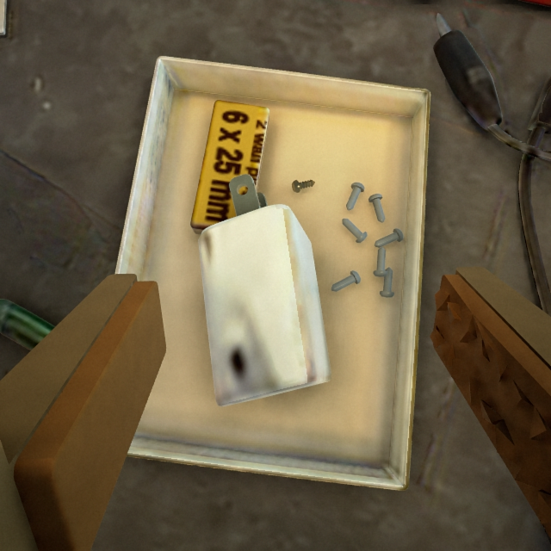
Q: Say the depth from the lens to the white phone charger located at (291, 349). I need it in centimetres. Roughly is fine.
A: 9 cm
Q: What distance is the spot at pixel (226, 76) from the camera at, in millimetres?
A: 135 mm
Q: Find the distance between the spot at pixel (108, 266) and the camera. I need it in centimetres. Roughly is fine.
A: 14 cm
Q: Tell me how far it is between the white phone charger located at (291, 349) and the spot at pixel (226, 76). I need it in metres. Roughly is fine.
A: 0.09 m
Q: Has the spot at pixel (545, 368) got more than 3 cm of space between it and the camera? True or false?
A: true
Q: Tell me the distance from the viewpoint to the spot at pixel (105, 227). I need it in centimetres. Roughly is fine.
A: 14 cm
